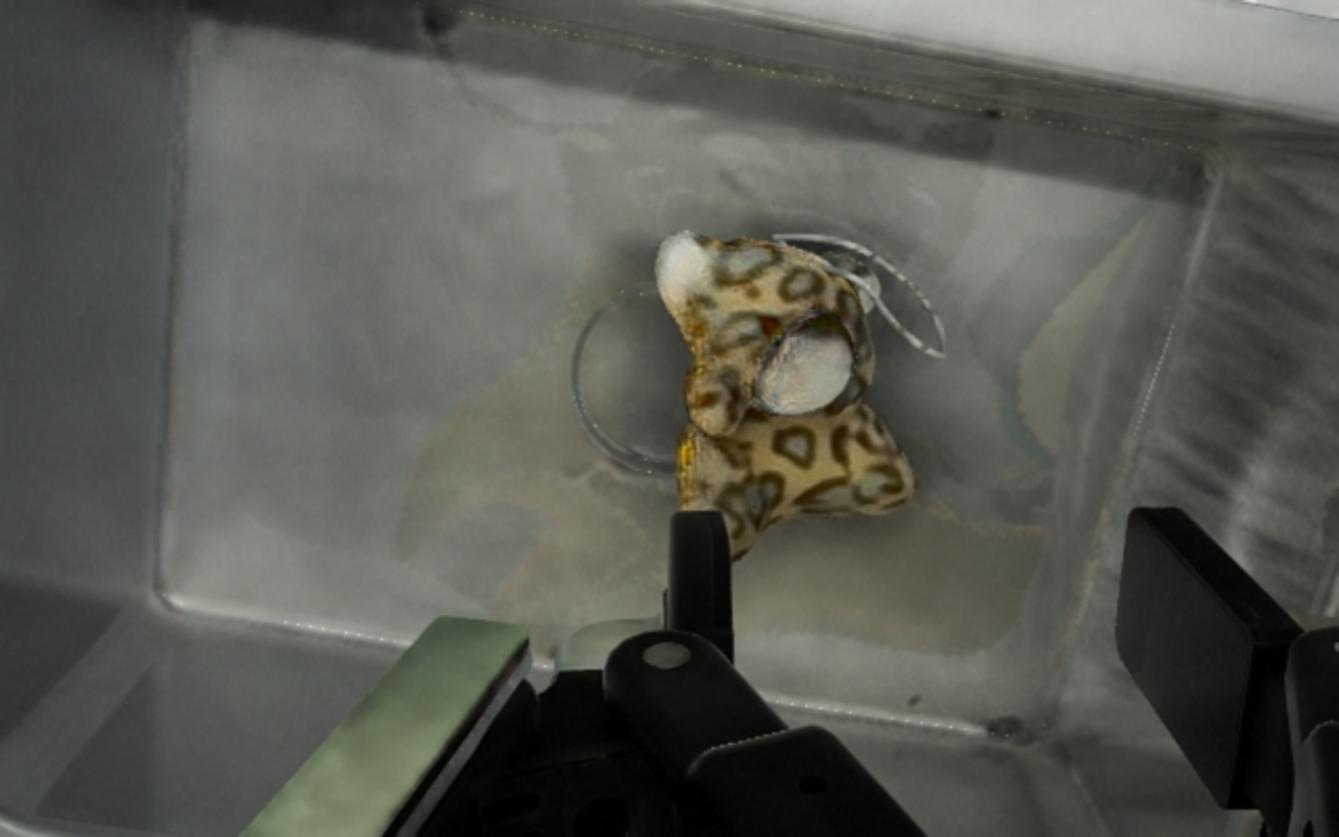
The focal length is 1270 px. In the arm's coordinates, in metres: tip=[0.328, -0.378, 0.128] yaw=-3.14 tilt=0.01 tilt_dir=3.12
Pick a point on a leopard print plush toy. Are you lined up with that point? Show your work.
Leopard print plush toy: at (827, 459)
Spot straight below the gripper: (838, 392)
Gap right in the picture ≈ -0.001 m
Gap up in the picture ≈ -0.014 m
Picture right, in the arm's axes = (cos(yaw), sin(yaw)) = (cos(-3.14), sin(-3.14)) = (-1.000, -0.002)
Picture up, in the arm's axes = (-sin(yaw), cos(yaw)) = (0.002, -1.000)
Move = gap right · picture right + gap up · picture up = -0.001 · (-1.000, -0.002) + (-0.014) · (0.002, -1.000) = (0.001, 0.014) m
Goal = tip + move = (0.328, -0.378) + (0.001, 0.014) = (0.329, -0.364) m
Distance to move = √(0.001² + 0.014²) = 0.014 m
Lined up (within 0.02 m)? 0.014 < 0.02, so yes
